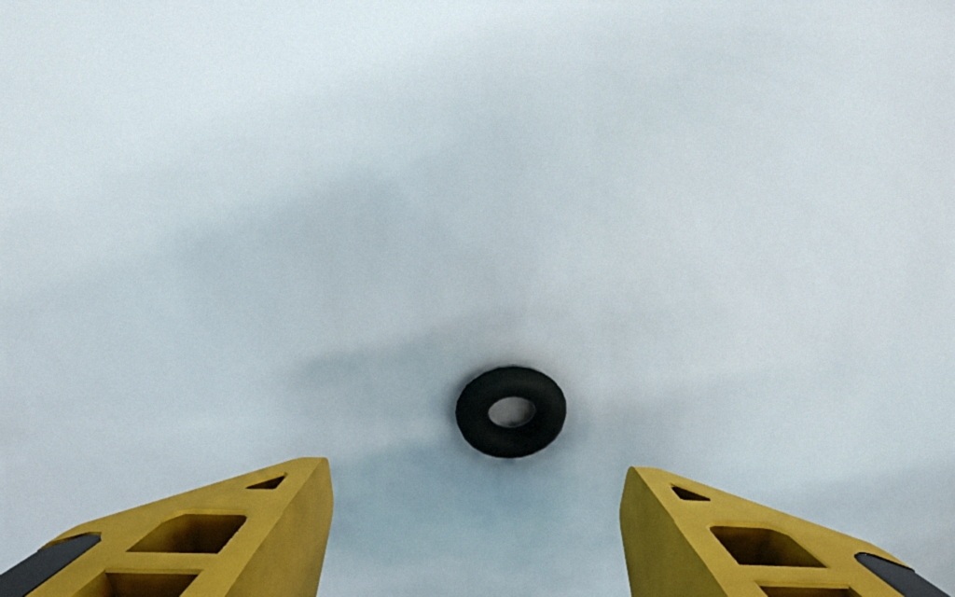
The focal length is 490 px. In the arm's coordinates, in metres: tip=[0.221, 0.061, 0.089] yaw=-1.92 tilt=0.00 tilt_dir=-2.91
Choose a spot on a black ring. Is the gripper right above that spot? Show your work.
Black ring: pixel (552, 412)
Spot straight below the gripper: (478, 417)
Offset right in the image ≈ 0.016 m
Offset up in the image ≈ 0.002 m
Image right, in the arm's axes = (cos(yaw), sin(yaw)) = (cos(-1.92), sin(-1.92)) = (-0.342, -0.940)
Image up, in the arm's axes = (-sin(yaw), cos(yaw)) = (0.940, -0.342)
Move = offset right × image right + offset up × image up = 0.016 × (-0.342, -0.940) + 0.002 × (0.940, -0.342) = (-0.004, -0.016) m
Goal = tip + move = (0.221, 0.061) + (-0.004, -0.016) = (0.217, 0.045) m
Distance to move = √((-0.004)² + (-0.016)²) = 0.016 m
Lined up (within 0.02 m)? 0.016 < 0.02, so yes
